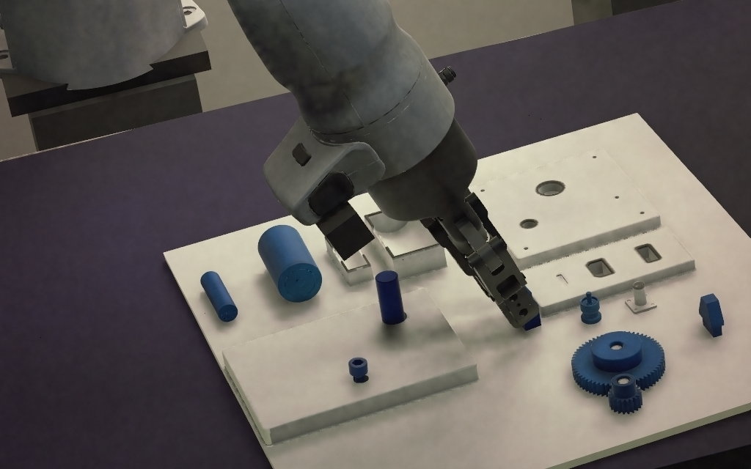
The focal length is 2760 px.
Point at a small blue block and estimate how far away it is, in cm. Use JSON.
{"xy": [709, 304], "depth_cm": 185.0}
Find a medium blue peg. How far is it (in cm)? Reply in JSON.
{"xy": [390, 284], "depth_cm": 188.5}
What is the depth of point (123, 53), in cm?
227.1
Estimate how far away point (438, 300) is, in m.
1.95
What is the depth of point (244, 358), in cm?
189.3
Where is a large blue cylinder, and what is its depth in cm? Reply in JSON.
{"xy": [293, 265], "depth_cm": 195.0}
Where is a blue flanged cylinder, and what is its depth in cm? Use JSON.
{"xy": [592, 304], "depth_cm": 189.0}
